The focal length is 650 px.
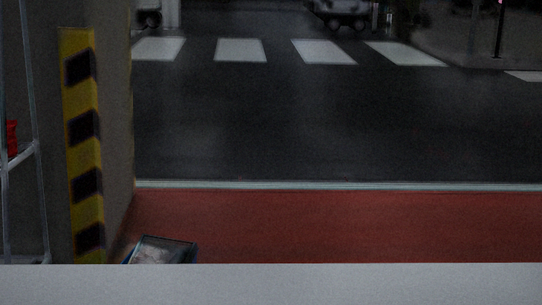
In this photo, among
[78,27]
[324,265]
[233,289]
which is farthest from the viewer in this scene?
[78,27]

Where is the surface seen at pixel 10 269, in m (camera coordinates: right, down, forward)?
(-0.185, 0.083, 0.462)

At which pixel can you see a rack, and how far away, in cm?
(4,175), 164.0 cm

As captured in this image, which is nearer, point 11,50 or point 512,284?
point 512,284

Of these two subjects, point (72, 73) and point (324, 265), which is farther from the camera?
point (72, 73)

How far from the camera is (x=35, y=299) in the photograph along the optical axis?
1.396ft

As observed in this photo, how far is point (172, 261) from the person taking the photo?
6.710ft

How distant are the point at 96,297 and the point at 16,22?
1.668m

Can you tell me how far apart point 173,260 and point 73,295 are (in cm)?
164.4

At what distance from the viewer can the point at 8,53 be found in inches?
75.79

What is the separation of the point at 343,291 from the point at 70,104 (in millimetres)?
1667

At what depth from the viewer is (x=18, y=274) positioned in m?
0.457

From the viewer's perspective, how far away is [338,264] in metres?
0.487

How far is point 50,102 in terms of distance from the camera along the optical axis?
1.973 meters

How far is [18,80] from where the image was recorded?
1.950 meters

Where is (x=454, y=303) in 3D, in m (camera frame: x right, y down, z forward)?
(0.123, 0.102, 0.438)

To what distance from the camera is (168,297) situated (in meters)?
0.433

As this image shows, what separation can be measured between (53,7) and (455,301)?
5.638 feet
